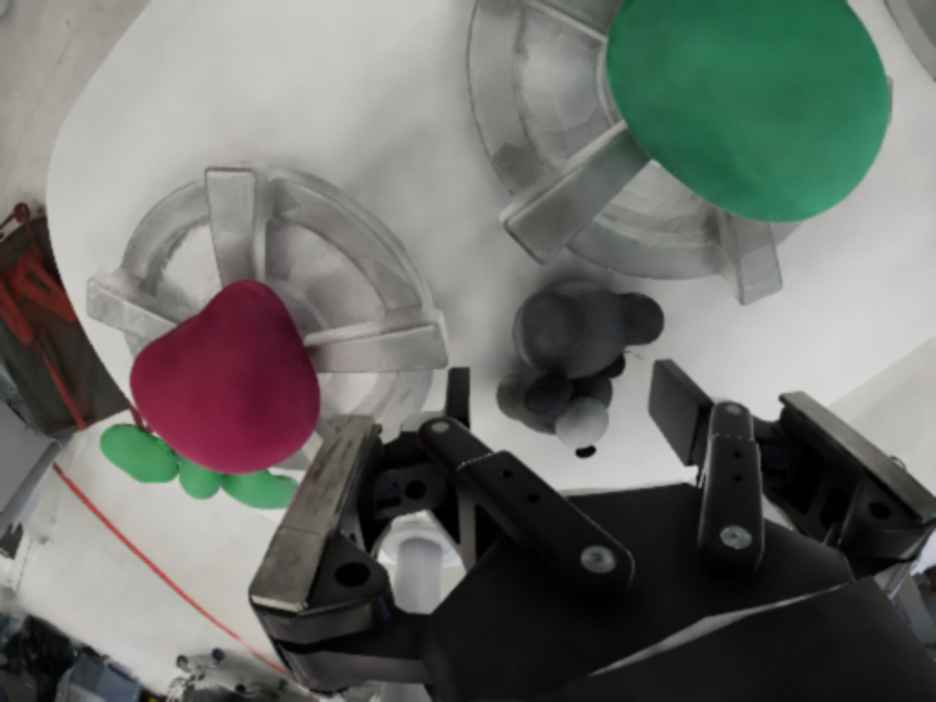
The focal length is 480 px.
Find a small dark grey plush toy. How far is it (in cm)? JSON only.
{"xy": [574, 337], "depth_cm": 13.1}
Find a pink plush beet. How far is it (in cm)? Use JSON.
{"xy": [251, 410], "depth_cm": 12.3}
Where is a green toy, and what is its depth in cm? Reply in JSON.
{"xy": [757, 134], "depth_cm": 6.8}
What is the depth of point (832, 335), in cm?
17.3
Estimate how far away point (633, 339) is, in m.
0.15
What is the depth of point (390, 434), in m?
0.19
